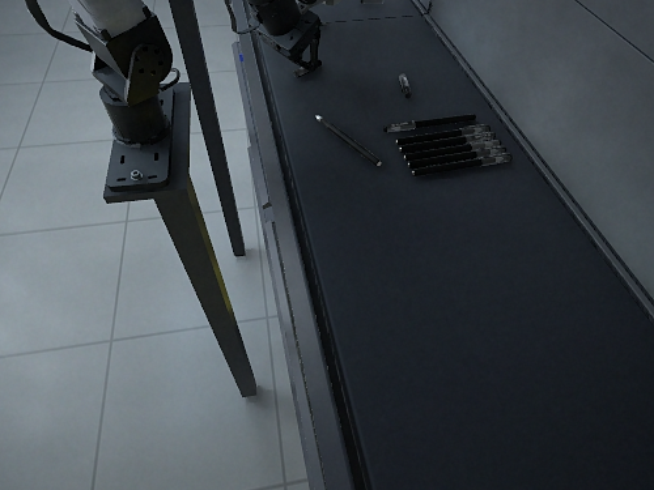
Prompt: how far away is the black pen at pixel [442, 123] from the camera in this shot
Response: 23.9in

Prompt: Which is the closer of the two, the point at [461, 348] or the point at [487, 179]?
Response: The point at [461, 348]

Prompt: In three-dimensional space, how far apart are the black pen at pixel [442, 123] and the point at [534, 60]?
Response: 5.6in

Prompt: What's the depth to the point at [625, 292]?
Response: 17.7in

